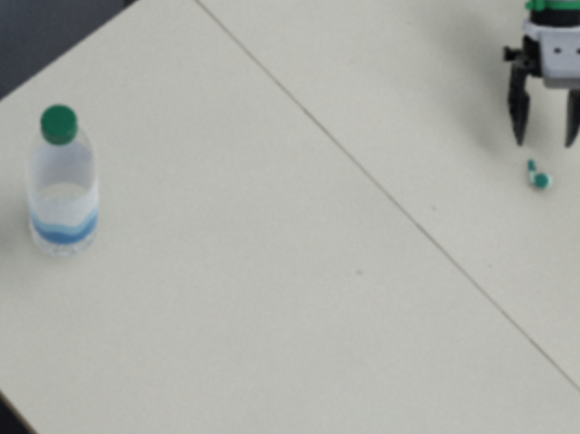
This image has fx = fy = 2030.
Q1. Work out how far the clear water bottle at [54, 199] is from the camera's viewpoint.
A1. The distance from the camera to the clear water bottle at [54, 199] comes out to 5.7 ft.

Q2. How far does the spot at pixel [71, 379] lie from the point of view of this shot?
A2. The spot at pixel [71, 379] lies at roughly 5.9 ft from the camera.

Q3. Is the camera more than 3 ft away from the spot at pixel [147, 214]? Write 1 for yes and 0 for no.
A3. 1

